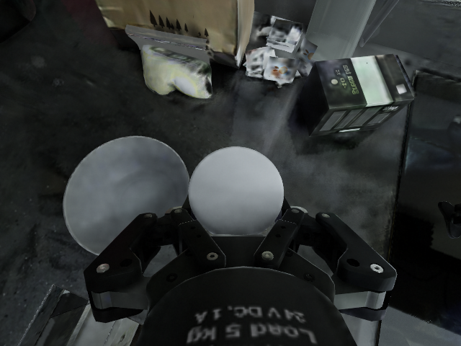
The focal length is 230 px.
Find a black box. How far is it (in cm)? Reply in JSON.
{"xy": [368, 99], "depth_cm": 33.3}
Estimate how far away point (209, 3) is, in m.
0.323
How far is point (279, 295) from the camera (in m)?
0.061
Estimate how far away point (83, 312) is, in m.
0.703
